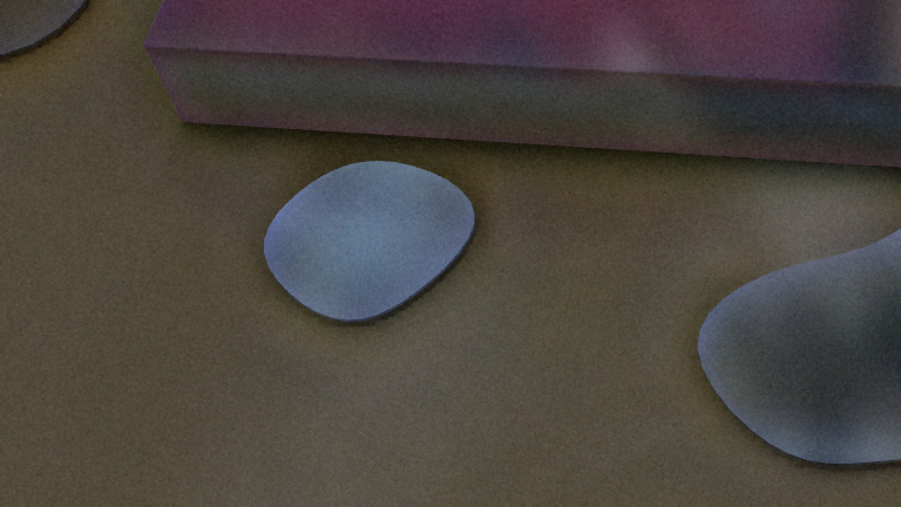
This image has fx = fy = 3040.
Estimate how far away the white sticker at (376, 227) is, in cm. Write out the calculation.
Real size: about 3.4 cm
Edge pixels: (294, 298), (437, 175)
Size in pixels = sqrt((437 - 294)^2 + (298 - 175)^2) = 189 px
Depth = focal length * real size / size in pixels = 3040 * 3.4 / 189 = 54.7 cm
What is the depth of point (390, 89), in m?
0.53
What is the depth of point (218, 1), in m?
0.55
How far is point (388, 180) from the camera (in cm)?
53.6
